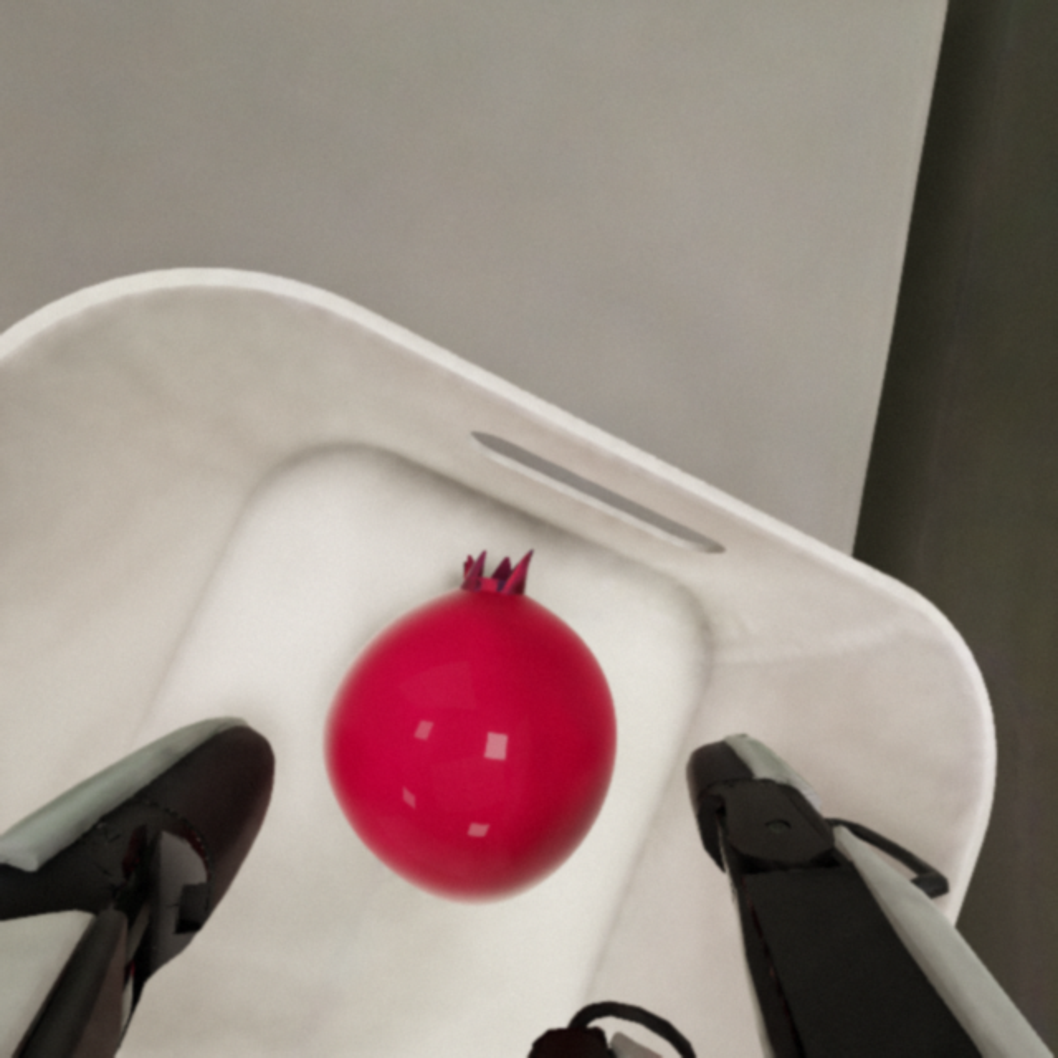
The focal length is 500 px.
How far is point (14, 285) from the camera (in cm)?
14.8
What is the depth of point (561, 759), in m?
0.108
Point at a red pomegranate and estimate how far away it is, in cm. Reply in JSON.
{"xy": [505, 754], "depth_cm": 10.2}
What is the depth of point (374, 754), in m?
0.105
